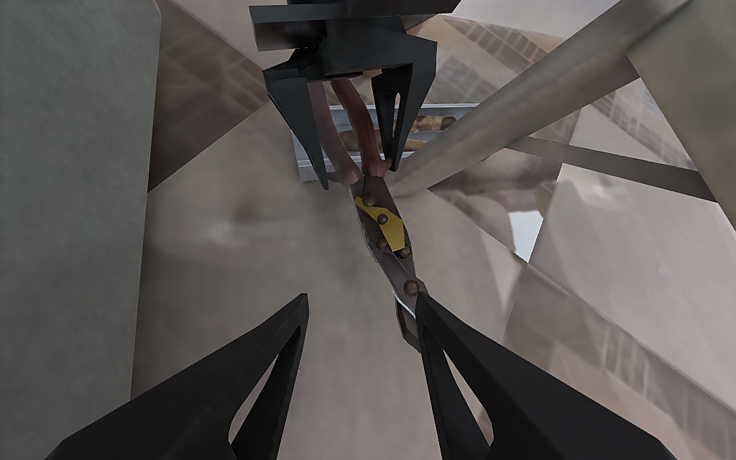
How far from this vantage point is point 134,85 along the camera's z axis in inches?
6.33

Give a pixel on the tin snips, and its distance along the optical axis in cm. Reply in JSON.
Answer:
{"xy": [379, 224], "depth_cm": 16.2}

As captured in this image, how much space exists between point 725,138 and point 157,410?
202 millimetres

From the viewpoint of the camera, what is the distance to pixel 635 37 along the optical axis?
0.11m

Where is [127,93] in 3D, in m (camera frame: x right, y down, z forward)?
(-0.168, -0.095, 0.154)

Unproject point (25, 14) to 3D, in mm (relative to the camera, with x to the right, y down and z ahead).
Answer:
(-152, -96, 98)

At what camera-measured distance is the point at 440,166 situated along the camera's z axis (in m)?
0.21

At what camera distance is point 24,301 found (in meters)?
0.09

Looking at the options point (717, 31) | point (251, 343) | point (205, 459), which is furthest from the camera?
point (717, 31)

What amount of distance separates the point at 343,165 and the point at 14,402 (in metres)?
0.18

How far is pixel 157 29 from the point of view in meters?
0.20

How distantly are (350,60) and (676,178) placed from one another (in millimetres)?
190

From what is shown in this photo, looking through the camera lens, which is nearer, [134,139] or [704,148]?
[704,148]

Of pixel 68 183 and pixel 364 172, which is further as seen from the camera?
pixel 364 172

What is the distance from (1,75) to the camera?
8.7 centimetres

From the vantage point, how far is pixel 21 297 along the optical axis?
0.09m

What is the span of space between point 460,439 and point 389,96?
217mm

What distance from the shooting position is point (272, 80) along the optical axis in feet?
0.42
